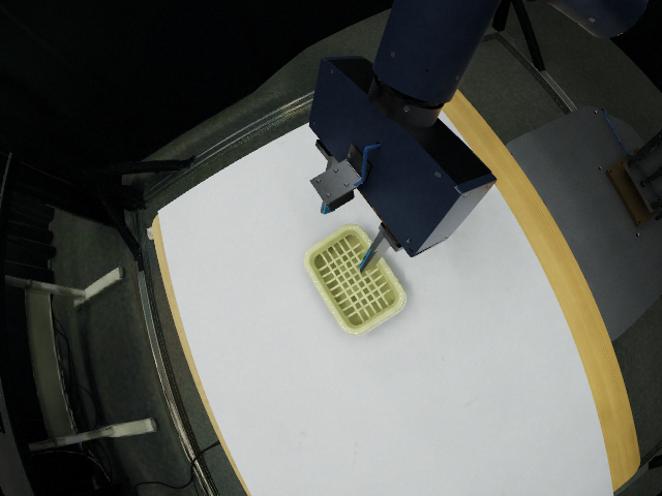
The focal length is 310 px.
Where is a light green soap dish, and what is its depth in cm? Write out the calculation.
Pixel: (311, 252)
Opposite edges: (325, 237), (382, 323)
Size in pixels = sqrt((382 - 325)^2 + (323 - 237)^2) = 103 px
Real size ≈ 12.3 cm
Depth = focal length * real size / size in pixels = 310 * 12.3 / 103 = 37.0 cm
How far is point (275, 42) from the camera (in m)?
1.234
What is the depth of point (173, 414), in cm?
102.3
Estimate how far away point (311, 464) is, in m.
0.345
